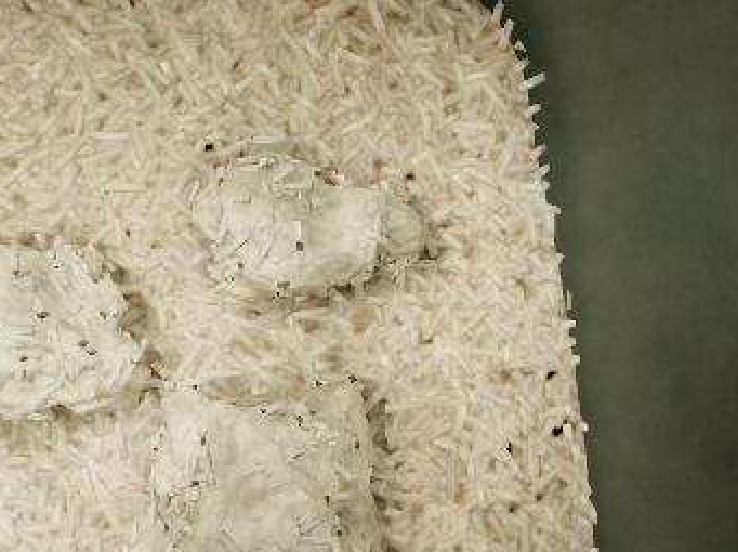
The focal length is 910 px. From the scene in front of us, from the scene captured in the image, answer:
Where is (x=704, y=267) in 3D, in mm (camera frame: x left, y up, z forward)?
(-52, 2, 143)

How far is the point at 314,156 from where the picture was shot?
0.165 metres

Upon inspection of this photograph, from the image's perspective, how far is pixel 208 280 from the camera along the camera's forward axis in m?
0.161

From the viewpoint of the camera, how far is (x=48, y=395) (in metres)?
0.146

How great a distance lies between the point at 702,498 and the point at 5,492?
0.119 meters

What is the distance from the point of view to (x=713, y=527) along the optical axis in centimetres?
14.9

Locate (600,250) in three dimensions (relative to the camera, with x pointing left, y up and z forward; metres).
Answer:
(-0.041, 0.005, 0.163)

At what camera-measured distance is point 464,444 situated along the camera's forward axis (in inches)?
6.66

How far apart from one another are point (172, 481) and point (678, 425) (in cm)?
8.4

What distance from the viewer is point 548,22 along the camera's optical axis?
0.163 m

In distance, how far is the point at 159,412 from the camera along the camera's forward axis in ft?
0.535

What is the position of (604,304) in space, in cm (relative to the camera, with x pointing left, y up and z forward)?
(-4.2, -0.5, 16.3)

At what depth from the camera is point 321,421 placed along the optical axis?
0.495 ft

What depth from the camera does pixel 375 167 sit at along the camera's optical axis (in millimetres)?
167
